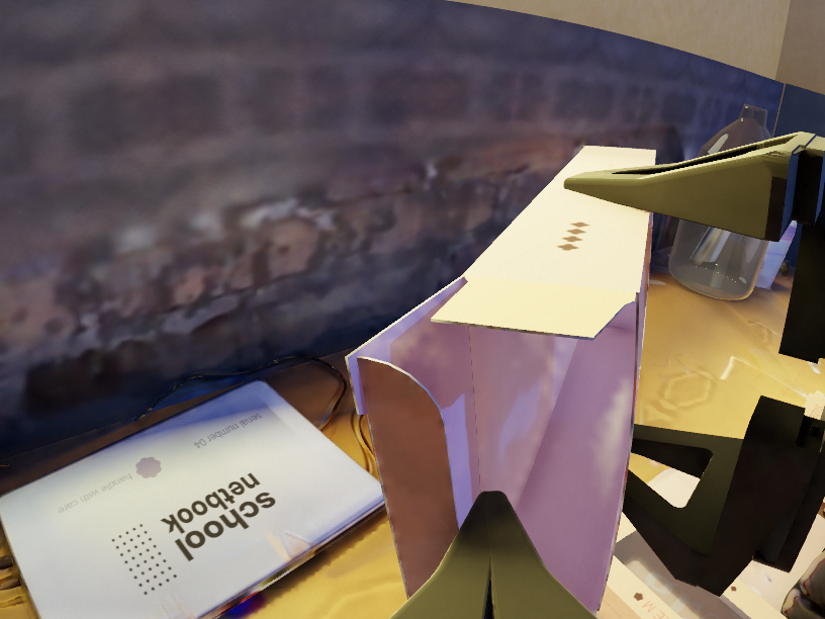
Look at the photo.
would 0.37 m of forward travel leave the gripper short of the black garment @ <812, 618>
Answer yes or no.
no
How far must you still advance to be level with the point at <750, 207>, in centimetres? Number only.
3.5
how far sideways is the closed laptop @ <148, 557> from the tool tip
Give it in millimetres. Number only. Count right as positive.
-254
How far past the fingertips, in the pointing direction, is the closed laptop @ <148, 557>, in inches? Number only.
6.3
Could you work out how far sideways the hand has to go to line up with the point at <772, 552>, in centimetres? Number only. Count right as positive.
8.5
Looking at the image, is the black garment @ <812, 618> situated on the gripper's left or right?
right
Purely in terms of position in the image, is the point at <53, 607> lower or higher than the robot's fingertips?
lower
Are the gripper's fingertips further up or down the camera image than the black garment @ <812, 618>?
up
